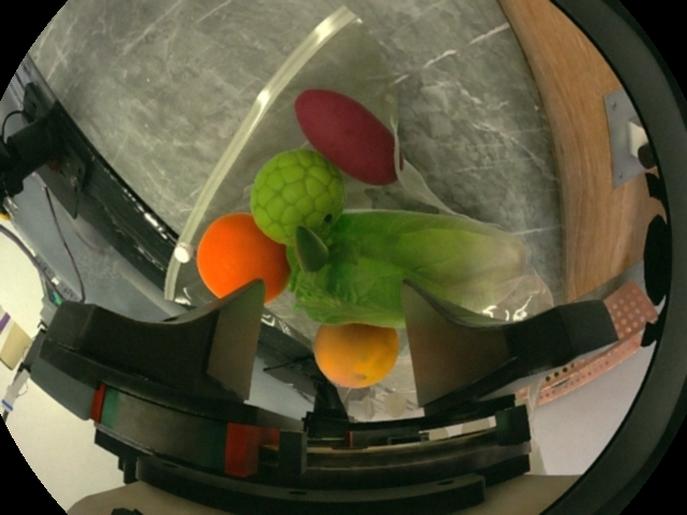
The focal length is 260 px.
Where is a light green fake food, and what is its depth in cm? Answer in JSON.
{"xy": [305, 189], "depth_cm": 14.4}
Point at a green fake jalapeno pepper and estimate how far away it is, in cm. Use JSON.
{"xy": [307, 250], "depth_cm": 14.6}
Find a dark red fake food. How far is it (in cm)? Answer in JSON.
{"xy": [361, 133], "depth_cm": 13.5}
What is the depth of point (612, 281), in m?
0.25
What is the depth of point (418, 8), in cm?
11.2
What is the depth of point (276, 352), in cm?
40.1
